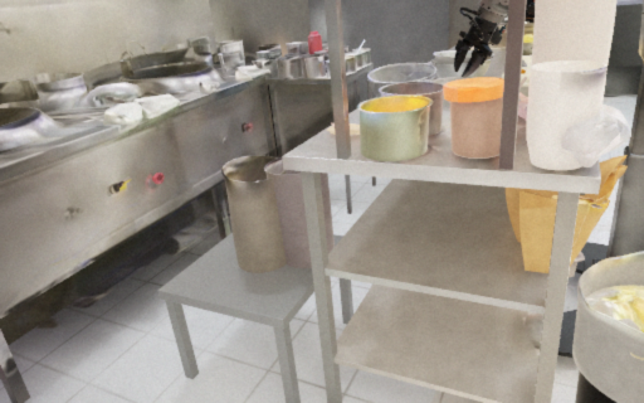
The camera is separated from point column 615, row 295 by 1.16 meters.
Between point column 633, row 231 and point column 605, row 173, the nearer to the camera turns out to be point column 605, row 173.
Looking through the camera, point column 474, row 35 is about 1.38 meters away.
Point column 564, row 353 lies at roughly 1.58 meters from the camera.
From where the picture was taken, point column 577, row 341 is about 1.13 meters away.
